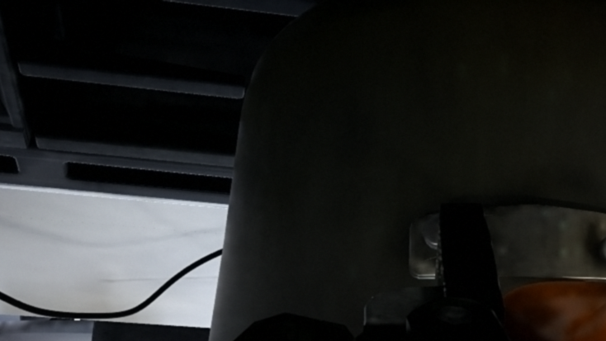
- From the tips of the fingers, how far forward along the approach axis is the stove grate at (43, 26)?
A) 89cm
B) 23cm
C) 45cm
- B
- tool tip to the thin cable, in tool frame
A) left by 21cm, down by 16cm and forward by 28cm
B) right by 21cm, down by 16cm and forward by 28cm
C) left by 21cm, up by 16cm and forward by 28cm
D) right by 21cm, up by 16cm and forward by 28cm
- A
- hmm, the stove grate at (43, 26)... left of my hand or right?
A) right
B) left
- B
